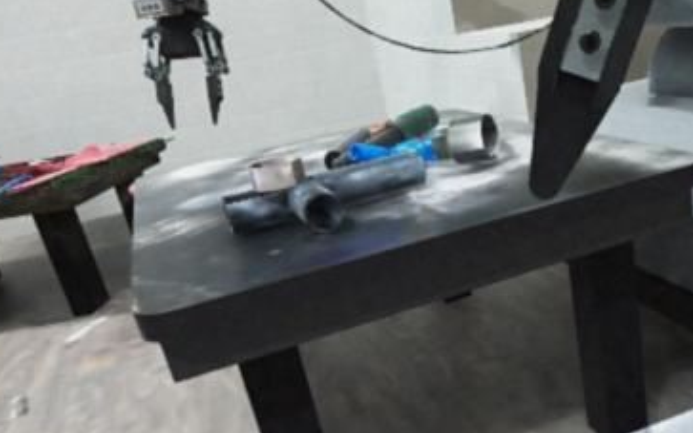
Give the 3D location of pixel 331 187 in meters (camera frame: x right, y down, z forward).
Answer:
(-0.011, -0.023, 0.638)

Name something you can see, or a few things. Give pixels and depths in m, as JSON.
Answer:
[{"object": "ring", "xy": [272, 178], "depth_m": 0.612}]

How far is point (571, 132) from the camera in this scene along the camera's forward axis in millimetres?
179

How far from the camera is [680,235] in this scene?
2.288ft

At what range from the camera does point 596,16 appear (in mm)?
163

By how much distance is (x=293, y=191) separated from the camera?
24.46 inches

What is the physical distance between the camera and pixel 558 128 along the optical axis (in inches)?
7.10

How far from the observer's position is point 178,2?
3.058 feet

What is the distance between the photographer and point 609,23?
0.534 ft

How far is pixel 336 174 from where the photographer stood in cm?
64.4
